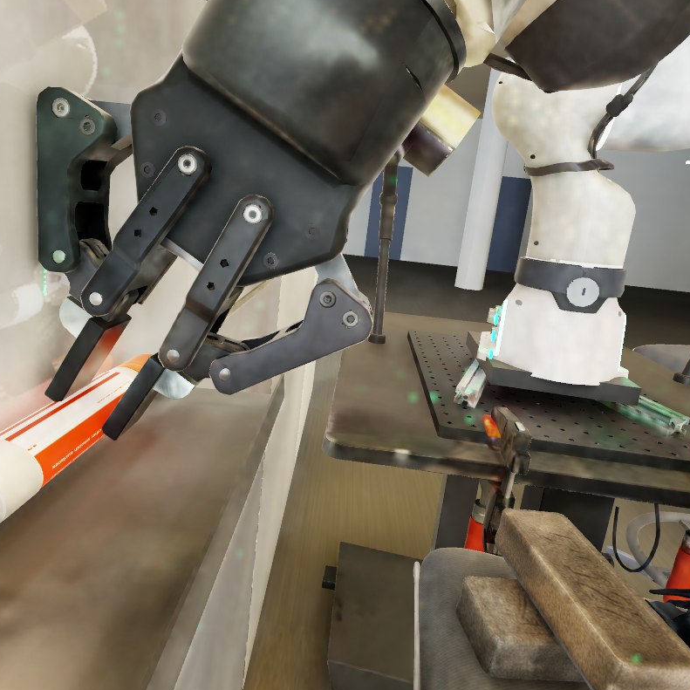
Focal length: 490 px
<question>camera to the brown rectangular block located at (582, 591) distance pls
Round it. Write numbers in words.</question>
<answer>Thirty-one centimetres</answer>
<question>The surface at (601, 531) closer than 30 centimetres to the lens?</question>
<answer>No</answer>
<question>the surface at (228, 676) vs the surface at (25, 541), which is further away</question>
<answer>The surface at (228, 676)</answer>
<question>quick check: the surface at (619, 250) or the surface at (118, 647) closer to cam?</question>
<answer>The surface at (118, 647)</answer>
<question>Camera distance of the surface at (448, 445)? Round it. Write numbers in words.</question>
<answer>Fifty-three centimetres</answer>
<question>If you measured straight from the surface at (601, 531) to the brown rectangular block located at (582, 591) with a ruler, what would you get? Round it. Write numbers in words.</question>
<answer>Thirty-four centimetres</answer>
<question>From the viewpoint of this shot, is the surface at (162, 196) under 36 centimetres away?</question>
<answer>Yes</answer>
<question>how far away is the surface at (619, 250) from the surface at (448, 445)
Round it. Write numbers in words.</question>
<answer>Thirty-one centimetres</answer>
